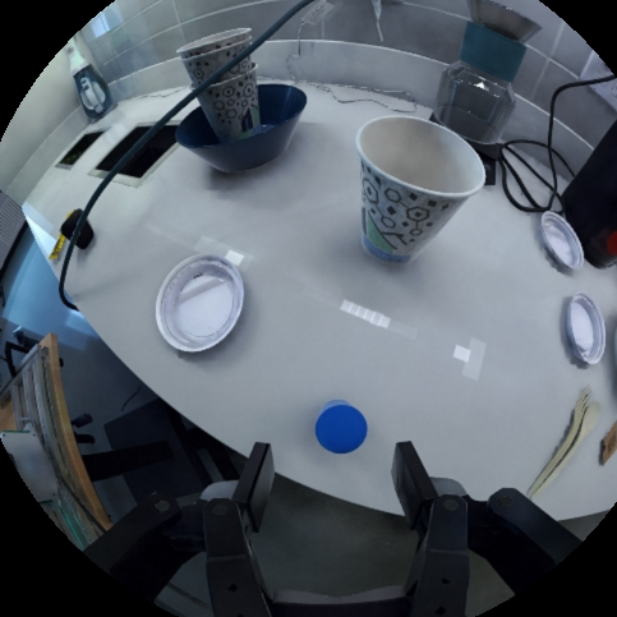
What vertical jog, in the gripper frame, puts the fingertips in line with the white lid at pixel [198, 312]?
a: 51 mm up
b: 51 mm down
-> a
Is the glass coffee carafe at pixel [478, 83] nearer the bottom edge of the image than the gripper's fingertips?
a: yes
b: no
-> b
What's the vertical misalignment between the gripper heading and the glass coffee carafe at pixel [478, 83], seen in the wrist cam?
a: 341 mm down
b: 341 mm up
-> b
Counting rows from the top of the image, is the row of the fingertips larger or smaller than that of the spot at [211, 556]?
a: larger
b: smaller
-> b
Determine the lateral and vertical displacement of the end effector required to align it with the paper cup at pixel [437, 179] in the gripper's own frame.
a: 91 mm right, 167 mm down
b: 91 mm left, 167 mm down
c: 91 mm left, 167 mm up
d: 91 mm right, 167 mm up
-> d
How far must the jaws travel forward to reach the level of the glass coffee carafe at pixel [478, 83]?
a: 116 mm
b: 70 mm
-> a
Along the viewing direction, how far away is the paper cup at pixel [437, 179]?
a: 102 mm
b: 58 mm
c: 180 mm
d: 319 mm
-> c
